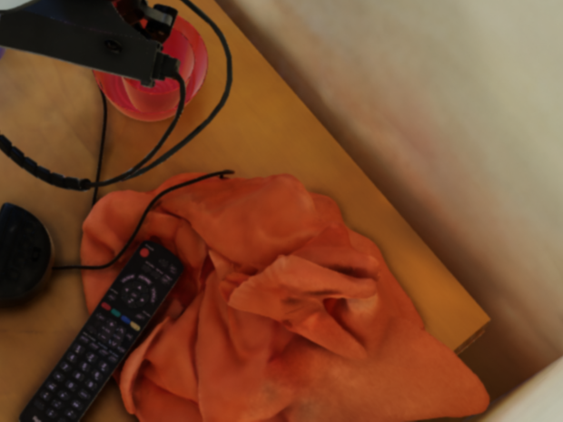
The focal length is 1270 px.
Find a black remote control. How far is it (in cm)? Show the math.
Pixel: (102, 356)
Endpoints: (82, 327), (124, 356)
Size in the image = sqrt((124 - 82)^2 + (356 - 327)^2) = 51 px
True size ≈ 4.9 cm
Depth = focal length * true size / size in the image = 1270 * 4.9 / 51 = 122.0 cm
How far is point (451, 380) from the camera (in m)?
1.178
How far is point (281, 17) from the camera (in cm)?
133.5
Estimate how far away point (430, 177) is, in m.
1.271
